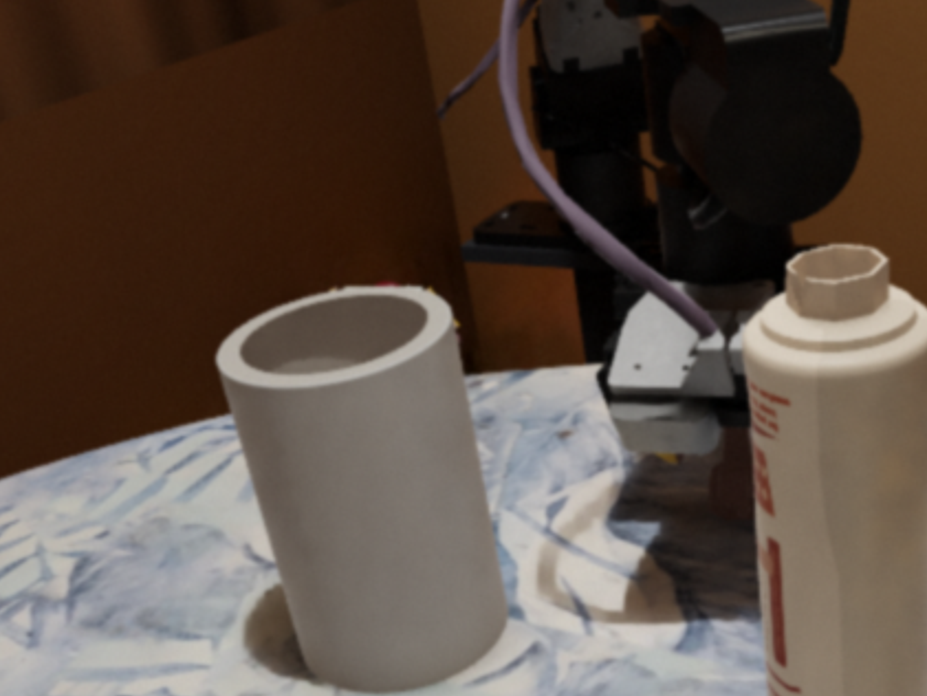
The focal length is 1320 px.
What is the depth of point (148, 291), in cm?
138.3
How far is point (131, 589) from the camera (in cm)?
67.4
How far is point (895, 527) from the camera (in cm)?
40.4
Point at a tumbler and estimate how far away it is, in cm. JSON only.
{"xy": [393, 474], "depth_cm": 51.6}
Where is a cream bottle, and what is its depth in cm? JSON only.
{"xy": [853, 408], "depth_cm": 38.0}
